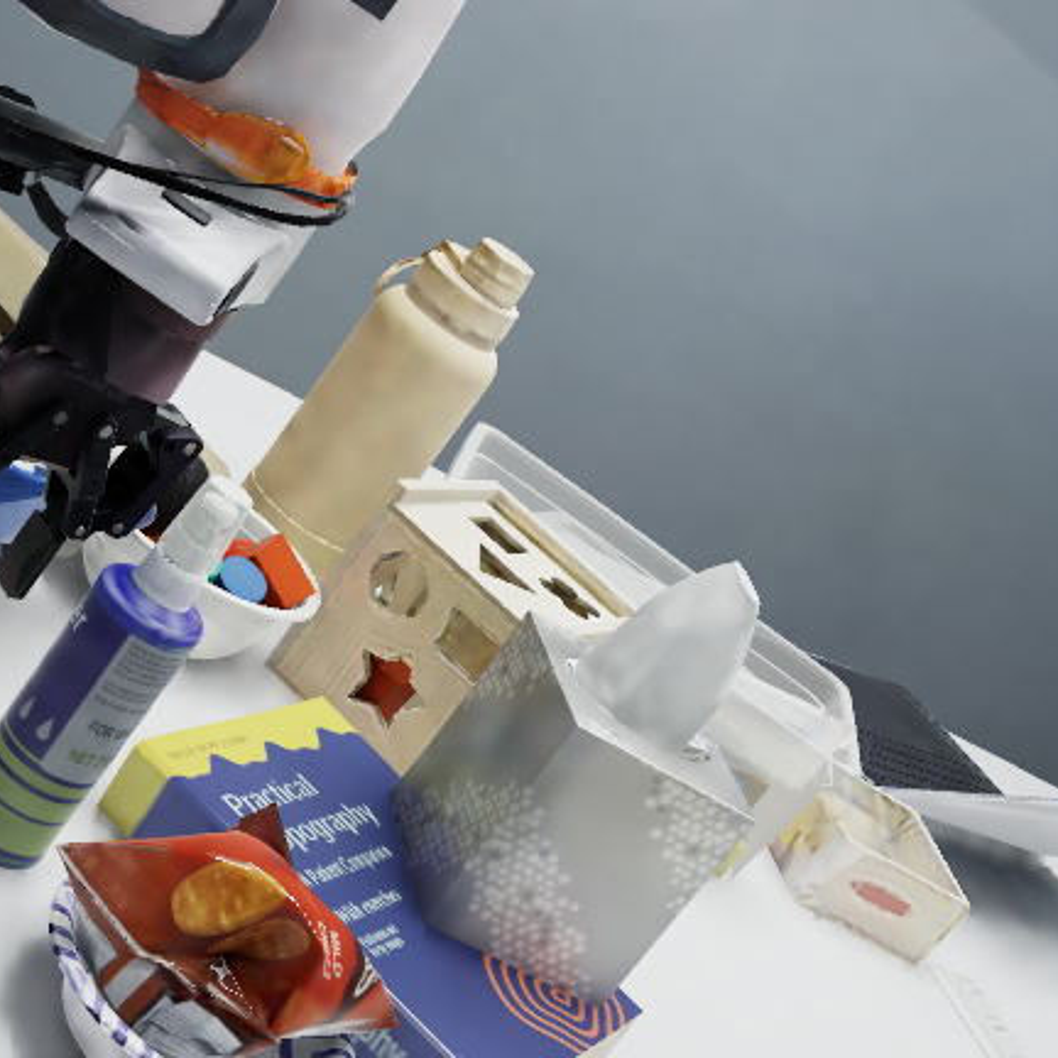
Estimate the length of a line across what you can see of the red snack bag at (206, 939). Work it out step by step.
Real size ≈ 10.1 cm
Edges: (85, 963), (335, 914)
Apparent size = √((335 − 85)² + (963 − 914)²) = 255 px
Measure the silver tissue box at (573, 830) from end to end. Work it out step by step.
Real size ≈ 15.3 cm
Edges: (441, 730), (680, 912)
Apparent size = √((680 − 441)² + (912 − 730)²) = 300 px
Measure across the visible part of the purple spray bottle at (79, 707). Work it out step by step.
Real size ≈ 5.0 cm
Edges: (31, 674), (127, 741)
Apparent size = √((127 − 31)² + (741 − 674)²) = 117 px
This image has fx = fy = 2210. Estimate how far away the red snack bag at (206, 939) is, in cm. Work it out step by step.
Distance from the camera = focal length × real size ÷ apparent size = 2210 × 10.1 ÷ 255 = 87.5 cm
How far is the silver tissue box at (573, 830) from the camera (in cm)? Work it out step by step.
Distance from the camera = focal length × real size ÷ apparent size = 2210 × 15.3 ÷ 300 = 112.7 cm
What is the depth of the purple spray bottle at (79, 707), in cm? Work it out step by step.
Distance from the camera = focal length × real size ÷ apparent size = 2210 × 5.0 ÷ 117 = 94.4 cm
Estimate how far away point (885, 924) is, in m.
1.567
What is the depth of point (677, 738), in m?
1.089
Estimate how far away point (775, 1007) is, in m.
1.369
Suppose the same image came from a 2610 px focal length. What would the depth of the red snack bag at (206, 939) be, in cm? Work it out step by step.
Distance from the camera = focal length × real size ÷ apparent size = 2610 × 10.1 ÷ 255 = 103.4 cm
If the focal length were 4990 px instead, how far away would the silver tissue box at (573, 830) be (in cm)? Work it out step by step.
Distance from the camera = focal length × real size ÷ apparent size = 4990 × 15.3 ÷ 300 = 254.5 cm
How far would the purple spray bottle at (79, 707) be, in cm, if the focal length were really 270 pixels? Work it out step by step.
Distance from the camera = focal length × real size ÷ apparent size = 270 × 5.0 ÷ 117 = 11.5 cm
